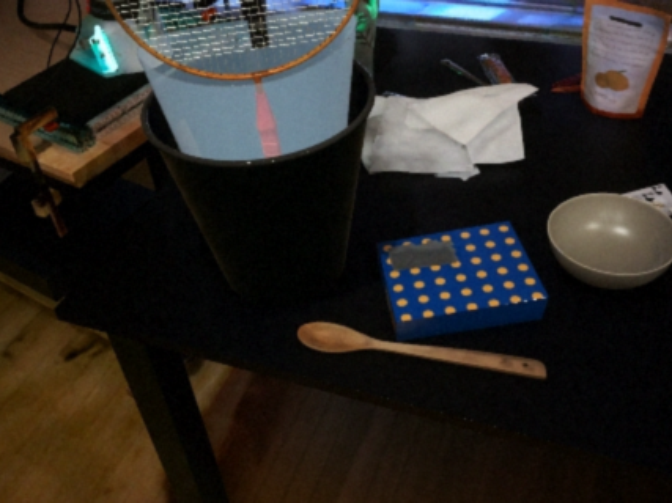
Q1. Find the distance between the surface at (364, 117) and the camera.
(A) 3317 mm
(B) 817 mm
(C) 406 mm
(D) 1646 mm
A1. (B) 817 mm

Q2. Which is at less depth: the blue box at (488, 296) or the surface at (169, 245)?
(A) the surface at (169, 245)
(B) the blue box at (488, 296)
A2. (B) the blue box at (488, 296)

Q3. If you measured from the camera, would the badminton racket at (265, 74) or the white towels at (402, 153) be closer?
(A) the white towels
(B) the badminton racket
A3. (B) the badminton racket

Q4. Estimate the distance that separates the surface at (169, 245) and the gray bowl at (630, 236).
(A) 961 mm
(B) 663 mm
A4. (B) 663 mm

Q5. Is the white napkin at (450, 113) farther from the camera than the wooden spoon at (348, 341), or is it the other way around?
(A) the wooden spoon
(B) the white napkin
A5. (B) the white napkin

